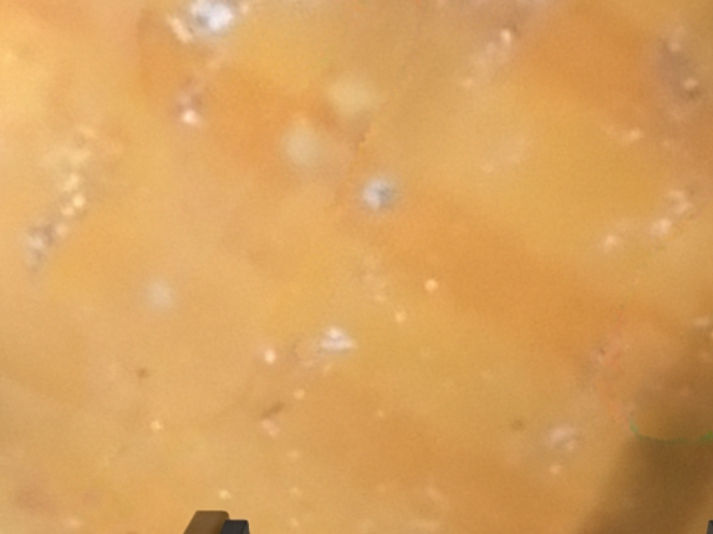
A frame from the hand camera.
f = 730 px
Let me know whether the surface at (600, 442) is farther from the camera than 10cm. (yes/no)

yes

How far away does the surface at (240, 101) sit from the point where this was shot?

roughly 16.2cm

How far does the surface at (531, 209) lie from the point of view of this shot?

roughly 16.6cm

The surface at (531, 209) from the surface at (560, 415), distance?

roughly 5.2cm

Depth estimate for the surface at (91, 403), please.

roughly 17.7cm

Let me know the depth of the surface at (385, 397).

roughly 17.6cm

